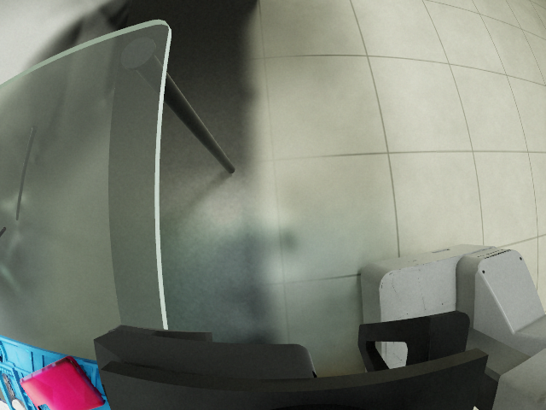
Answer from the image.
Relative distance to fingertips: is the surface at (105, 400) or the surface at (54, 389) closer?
The surface at (105, 400)

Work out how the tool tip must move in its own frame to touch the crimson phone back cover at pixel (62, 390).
10.8 inches left, 5.8 inches down and 3.2 inches forward

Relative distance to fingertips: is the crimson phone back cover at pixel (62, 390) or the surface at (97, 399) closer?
The surface at (97, 399)

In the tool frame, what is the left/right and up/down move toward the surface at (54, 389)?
11.5 inches left and 6.0 inches down

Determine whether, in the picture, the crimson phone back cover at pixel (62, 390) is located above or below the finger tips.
Below

